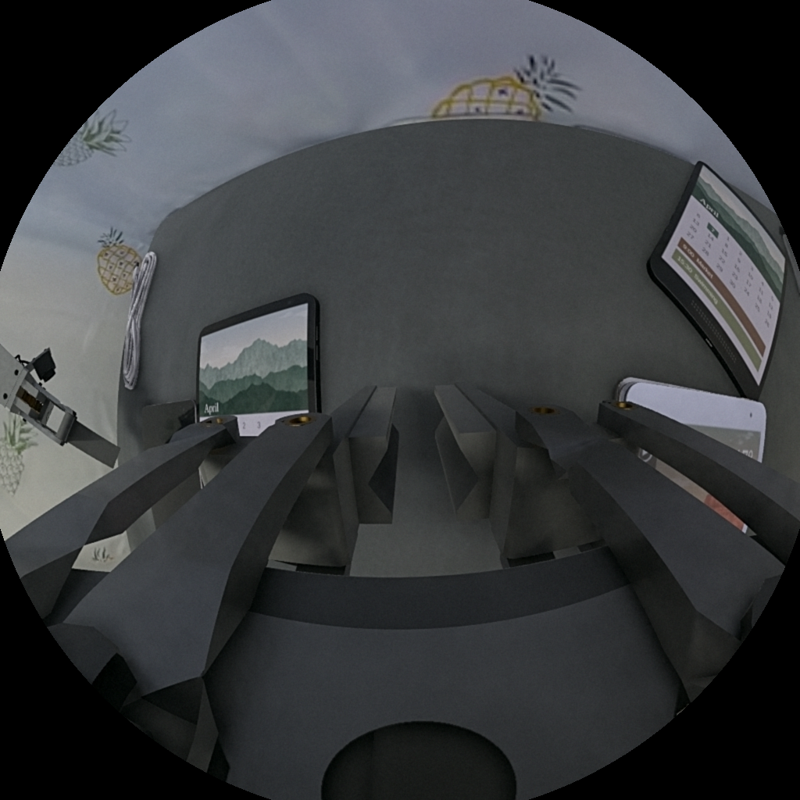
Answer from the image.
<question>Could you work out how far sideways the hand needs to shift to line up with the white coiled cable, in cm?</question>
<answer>My estimate is 35.7 centimetres left.</answer>
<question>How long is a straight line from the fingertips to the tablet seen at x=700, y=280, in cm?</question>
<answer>About 20.9 centimetres.</answer>
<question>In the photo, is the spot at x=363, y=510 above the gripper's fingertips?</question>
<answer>No.</answer>
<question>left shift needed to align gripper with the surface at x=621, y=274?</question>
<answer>no</answer>
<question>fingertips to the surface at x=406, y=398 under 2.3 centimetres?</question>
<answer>no</answer>
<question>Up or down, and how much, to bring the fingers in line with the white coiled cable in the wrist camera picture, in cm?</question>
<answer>Target offset 5.6 centimetres up.</answer>
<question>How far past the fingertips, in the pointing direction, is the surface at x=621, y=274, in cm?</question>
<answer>Estimated 4.0 centimetres.</answer>
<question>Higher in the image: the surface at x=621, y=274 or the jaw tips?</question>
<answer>The surface at x=621, y=274 is higher in the image.</answer>
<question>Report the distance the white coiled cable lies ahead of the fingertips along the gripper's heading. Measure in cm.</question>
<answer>Something like 15.4 centimetres.</answer>
